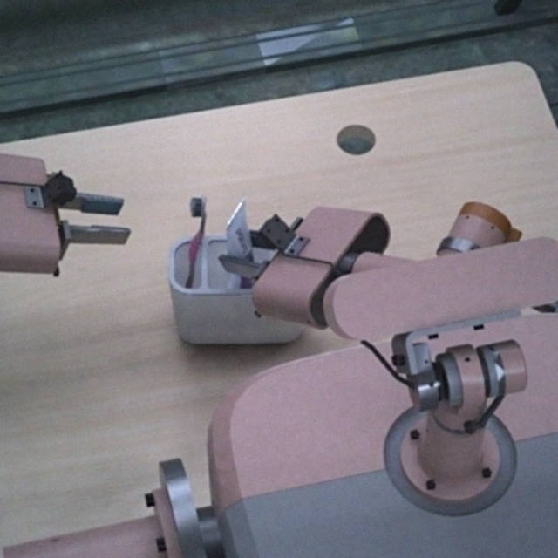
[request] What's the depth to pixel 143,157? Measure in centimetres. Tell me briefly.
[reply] It's about 215 centimetres away.
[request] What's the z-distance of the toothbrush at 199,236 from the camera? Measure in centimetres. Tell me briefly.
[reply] About 193 centimetres.
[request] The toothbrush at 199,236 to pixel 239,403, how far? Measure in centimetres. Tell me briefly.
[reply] Roughly 73 centimetres.
